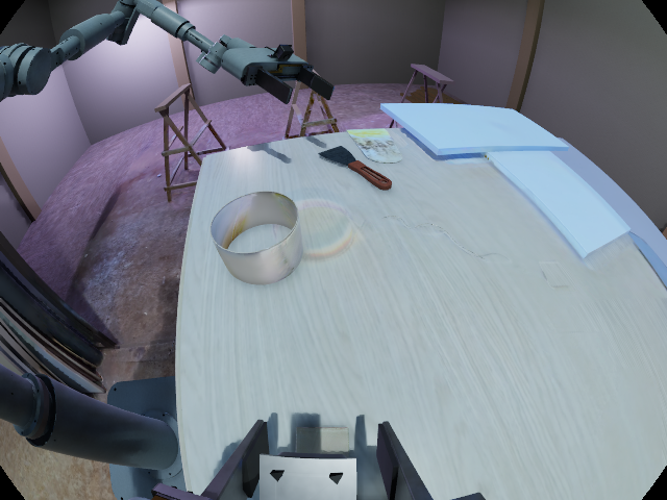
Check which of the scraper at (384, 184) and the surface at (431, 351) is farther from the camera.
the scraper at (384, 184)
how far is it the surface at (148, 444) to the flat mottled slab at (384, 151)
0.961 meters
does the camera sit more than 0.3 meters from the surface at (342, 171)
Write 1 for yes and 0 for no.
1
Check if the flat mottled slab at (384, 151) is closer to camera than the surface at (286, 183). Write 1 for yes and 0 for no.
0
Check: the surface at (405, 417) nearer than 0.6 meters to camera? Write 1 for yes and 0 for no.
1
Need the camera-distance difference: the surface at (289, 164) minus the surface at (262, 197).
0.158 meters
